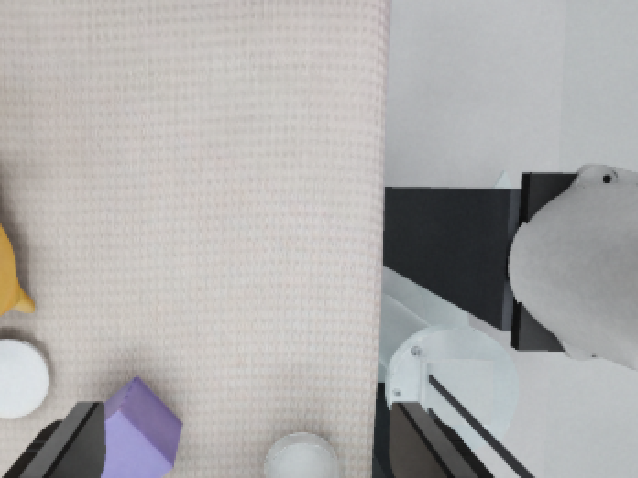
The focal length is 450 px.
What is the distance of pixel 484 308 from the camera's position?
0.509 m

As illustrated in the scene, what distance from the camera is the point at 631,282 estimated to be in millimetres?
355

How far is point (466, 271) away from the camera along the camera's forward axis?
0.546 metres

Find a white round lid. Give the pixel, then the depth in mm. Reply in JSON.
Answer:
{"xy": [22, 376], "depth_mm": 379}

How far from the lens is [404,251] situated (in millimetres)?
734

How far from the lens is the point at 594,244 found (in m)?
0.392

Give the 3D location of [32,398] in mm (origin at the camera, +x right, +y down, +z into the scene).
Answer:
(-277, 151, 383)

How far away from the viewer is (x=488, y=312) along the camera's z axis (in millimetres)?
502

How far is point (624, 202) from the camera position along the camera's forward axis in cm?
40.0

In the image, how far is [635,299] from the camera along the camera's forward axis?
0.353 m
